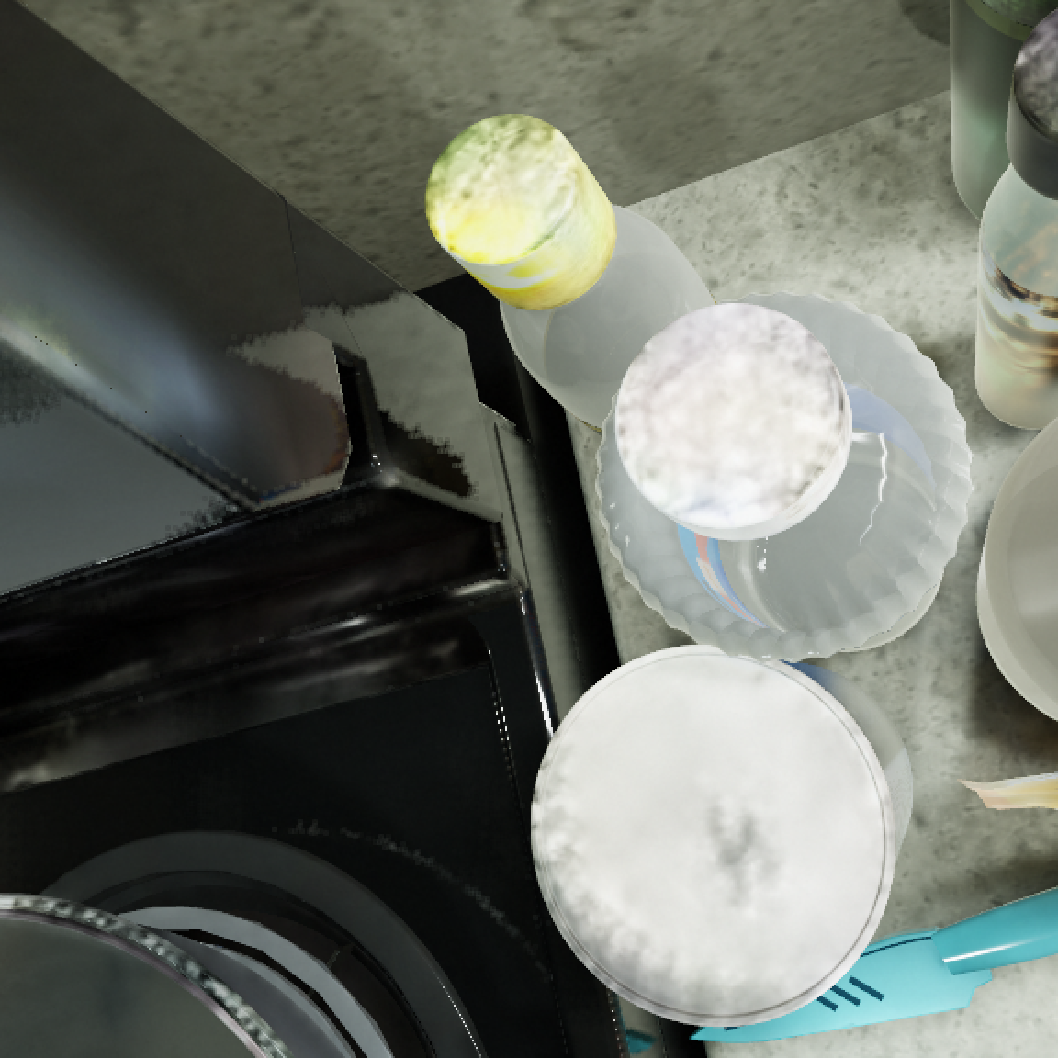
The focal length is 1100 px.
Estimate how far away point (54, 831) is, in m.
0.413
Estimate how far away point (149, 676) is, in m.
0.389
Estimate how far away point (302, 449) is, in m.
0.247
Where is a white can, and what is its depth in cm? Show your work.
Location: (691, 900)
Endpoints: (534, 790), (892, 880)
Span in pixels = √((892 - 534)² + (880 - 790)²) = 369 px
True span ≈ 8.6 cm
Depth = focal length × true span / span in pixels = 1100 × 8.6 / 369 = 25.6 cm
